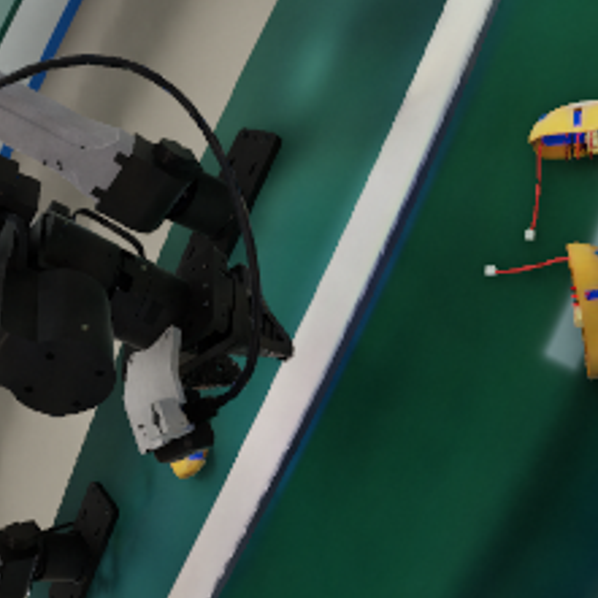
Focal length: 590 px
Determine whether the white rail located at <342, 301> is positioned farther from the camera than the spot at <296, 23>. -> No.
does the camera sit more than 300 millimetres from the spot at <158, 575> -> Yes.
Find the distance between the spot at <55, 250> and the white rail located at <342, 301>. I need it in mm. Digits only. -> 252
